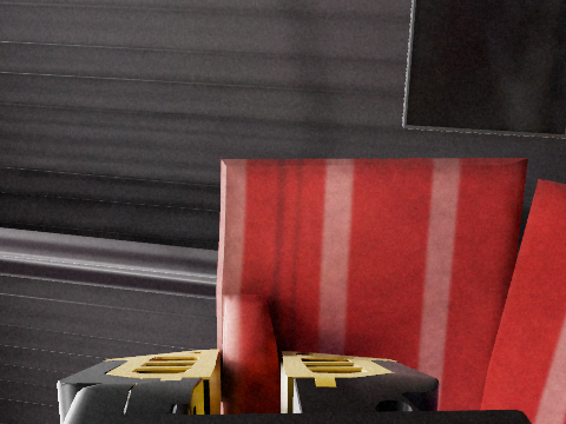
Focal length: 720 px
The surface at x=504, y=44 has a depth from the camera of 1.40 meters.
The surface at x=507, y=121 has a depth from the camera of 1.45 meters.
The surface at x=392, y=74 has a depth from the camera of 1.95 meters.
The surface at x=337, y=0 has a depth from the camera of 1.83 meters.
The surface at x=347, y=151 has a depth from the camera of 2.07 meters.
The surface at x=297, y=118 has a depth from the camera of 2.06 meters.
